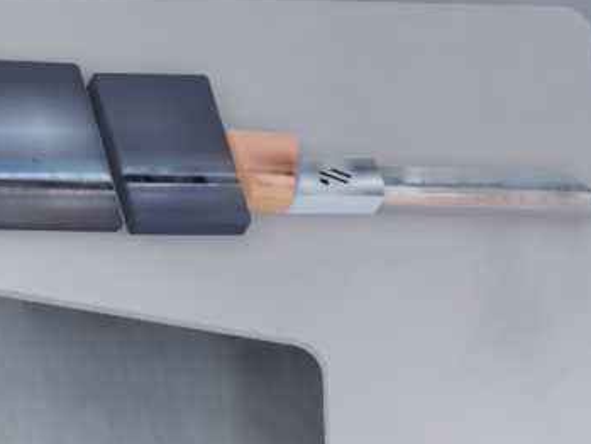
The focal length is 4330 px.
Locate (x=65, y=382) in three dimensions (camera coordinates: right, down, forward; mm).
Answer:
(-235, 163, 4417)

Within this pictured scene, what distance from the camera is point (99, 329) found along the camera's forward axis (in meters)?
4.467

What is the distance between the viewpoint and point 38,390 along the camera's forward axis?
4399mm

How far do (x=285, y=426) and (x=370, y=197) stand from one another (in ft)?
0.862

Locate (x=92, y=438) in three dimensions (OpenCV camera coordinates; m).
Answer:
(-0.206, 0.219, 4.391)

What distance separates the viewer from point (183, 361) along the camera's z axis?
4484mm

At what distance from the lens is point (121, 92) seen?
437.0 cm

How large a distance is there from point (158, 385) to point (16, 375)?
154mm

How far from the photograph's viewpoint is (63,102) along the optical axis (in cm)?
435.5

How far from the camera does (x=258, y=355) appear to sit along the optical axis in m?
4.523

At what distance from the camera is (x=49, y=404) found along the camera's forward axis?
439.5 cm

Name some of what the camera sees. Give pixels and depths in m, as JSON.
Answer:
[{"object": "small silvery block", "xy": [325, 180], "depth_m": 4.395}, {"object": "slim silvery rod", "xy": [515, 188], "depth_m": 4.498}, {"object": "dark glossy block", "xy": [31, 133], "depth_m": 4.320}, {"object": "copper-orange block", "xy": [265, 163], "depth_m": 4.382}]

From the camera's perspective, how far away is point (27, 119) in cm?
432.7
